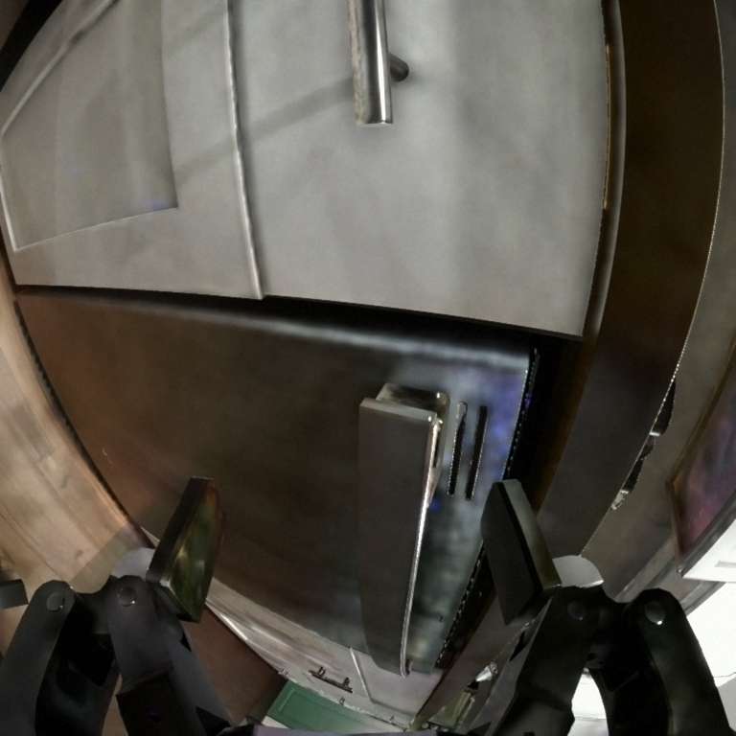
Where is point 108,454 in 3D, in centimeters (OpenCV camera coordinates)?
(-45.3, 15.2, 53.4)

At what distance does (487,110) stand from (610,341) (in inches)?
3.93

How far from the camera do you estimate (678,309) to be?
0.346ft

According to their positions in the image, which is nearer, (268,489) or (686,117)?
(686,117)

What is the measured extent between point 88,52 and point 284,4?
0.212 metres

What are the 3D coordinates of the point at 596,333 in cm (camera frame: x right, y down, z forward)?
(9.1, -1.4, 13.0)

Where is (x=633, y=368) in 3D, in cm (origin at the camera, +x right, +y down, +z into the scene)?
(10.7, 0.0, 12.5)

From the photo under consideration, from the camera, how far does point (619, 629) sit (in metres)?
0.053

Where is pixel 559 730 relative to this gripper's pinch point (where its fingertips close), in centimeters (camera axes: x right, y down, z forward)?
(3.3, 2.0, -7.9)

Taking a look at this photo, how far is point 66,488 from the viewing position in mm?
652

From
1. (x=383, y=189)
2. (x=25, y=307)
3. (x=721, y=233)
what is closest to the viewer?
(x=383, y=189)

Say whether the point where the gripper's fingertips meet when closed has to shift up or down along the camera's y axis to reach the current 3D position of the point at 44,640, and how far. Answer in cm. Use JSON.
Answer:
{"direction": "down", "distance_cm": 2.2}

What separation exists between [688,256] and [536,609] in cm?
12.5

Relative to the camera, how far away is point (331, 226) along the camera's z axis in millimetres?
163

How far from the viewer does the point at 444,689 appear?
472mm

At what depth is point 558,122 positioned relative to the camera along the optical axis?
102 mm

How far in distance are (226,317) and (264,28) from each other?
6.65 inches

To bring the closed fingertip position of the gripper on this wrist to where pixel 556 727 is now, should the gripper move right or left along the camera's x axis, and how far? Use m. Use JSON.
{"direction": "right", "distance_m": 0.032}

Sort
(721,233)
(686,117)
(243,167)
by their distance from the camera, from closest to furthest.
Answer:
(686,117)
(243,167)
(721,233)

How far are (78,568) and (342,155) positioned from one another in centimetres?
109.7

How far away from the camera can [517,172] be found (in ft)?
0.391

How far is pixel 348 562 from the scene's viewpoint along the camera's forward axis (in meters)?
0.323

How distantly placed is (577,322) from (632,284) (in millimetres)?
31

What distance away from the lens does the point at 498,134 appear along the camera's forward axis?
0.374ft

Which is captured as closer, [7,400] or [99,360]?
[99,360]

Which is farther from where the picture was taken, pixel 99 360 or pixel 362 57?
pixel 99 360

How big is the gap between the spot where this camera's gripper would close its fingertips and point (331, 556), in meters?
0.268
